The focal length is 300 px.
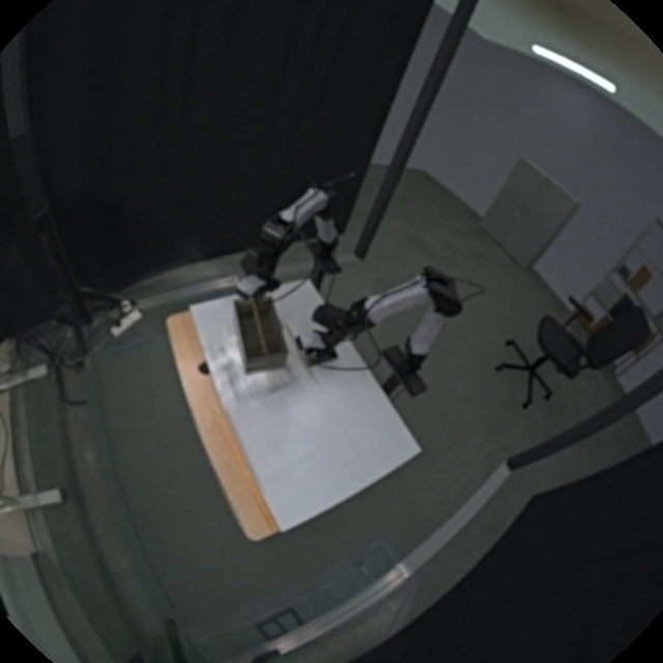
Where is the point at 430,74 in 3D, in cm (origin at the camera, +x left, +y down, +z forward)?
(-57.0, -148.2, 119.9)

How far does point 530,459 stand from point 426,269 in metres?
1.446

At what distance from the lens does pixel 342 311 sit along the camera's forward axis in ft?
2.797

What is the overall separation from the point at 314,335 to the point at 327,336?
0.140 feet

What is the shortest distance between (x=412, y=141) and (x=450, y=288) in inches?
53.61

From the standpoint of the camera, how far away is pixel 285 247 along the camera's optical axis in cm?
78.1

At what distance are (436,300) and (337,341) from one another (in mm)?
324

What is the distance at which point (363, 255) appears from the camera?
2.307 metres

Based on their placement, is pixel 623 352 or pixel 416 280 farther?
pixel 623 352

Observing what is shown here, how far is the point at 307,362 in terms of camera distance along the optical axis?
0.976 meters

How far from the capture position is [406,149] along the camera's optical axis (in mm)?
1596

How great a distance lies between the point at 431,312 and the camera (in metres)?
0.793

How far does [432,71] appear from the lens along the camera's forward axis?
3.876ft

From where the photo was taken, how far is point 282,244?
0.780 m

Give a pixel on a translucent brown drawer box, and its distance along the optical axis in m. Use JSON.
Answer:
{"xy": [258, 351], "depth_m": 0.849}

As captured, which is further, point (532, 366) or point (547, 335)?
point (532, 366)

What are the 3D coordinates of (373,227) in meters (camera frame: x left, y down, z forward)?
(-0.308, -0.766, 2.090)

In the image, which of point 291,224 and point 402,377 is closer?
point 291,224
